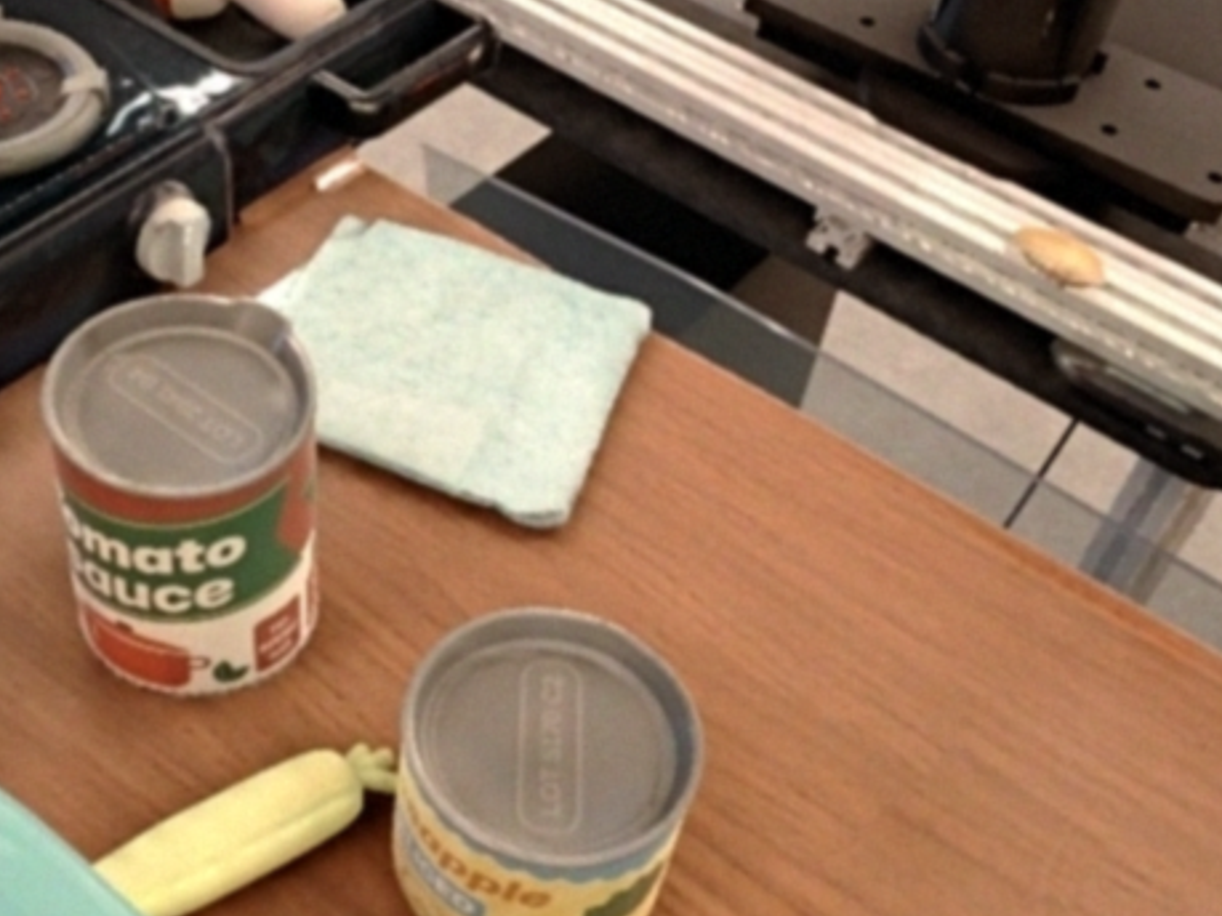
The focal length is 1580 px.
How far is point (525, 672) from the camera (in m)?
0.37
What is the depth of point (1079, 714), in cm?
42.8
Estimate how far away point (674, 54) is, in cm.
63.0
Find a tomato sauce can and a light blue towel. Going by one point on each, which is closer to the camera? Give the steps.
Tomato sauce can: at (182, 528), depth ≈ 36.5 cm
Light blue towel: at (507, 400), depth ≈ 48.5 cm
Compare the depths: 36.5 < 48.5
Answer: tomato sauce can
